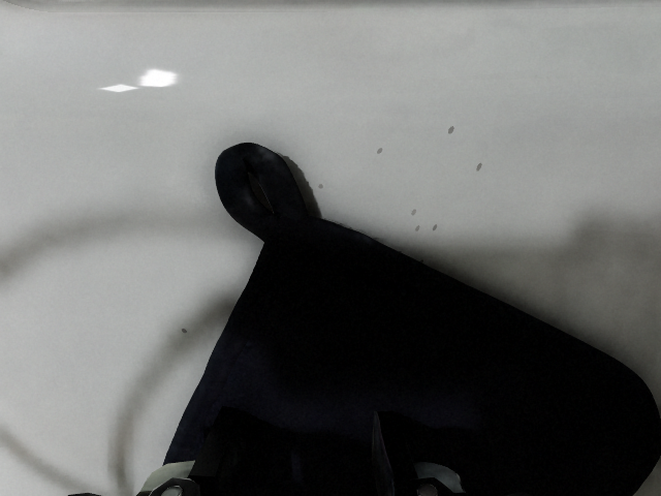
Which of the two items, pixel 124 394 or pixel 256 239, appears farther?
pixel 124 394

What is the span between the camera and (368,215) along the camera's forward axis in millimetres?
129

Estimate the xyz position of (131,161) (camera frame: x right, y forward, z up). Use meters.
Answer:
(-0.055, 0.123, 0.024)

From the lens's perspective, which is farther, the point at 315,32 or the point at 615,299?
the point at 615,299

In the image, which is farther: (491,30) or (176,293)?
(176,293)

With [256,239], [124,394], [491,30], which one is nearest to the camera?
[491,30]

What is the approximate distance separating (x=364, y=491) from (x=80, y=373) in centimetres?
10.5

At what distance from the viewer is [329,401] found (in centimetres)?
13.8

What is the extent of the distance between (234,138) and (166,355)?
7.7 centimetres

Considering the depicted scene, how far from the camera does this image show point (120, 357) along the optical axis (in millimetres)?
149

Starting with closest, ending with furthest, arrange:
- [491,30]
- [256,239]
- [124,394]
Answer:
[491,30] < [256,239] < [124,394]

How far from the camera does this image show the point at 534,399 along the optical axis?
139 millimetres

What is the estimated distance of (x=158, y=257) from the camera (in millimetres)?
135

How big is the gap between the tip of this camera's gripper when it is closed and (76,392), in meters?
0.082

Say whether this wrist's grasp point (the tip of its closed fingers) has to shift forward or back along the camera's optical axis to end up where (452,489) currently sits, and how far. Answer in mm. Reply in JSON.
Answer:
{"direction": "back", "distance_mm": 39}

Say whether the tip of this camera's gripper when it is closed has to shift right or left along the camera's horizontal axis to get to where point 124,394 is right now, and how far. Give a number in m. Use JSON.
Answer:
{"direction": "left", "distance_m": 0.065}

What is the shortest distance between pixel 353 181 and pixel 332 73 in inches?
1.13

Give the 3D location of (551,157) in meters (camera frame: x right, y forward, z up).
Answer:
(0.060, 0.121, 0.025)

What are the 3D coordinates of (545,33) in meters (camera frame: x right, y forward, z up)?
(0.054, 0.112, 0.054)

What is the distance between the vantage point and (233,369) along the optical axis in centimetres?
13.7

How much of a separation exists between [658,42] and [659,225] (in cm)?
5.0

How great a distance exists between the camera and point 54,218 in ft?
0.424

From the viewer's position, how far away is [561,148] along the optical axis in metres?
0.120

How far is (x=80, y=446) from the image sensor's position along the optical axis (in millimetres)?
164

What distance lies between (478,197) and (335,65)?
0.054 metres

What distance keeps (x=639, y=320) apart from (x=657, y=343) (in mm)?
12

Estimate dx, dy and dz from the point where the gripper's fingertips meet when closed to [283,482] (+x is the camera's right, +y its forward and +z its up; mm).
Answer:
(-9, 5, -21)
